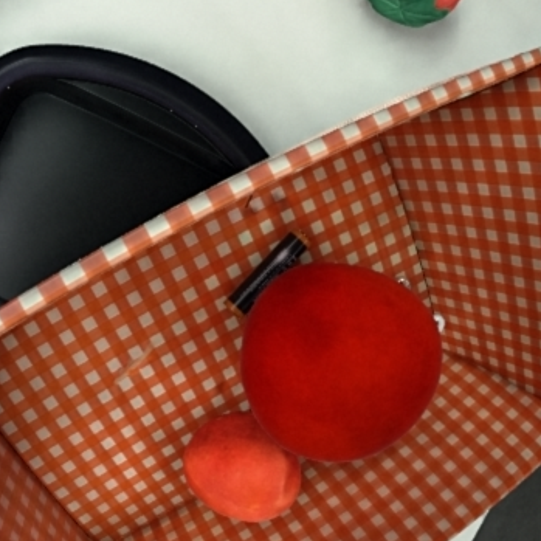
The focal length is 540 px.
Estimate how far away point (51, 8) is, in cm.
21.5
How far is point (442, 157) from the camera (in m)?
0.199
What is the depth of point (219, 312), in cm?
23.0
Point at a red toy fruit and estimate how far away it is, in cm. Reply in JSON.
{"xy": [349, 400], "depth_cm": 16.7}
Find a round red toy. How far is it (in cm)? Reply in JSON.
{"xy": [254, 472], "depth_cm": 20.9}
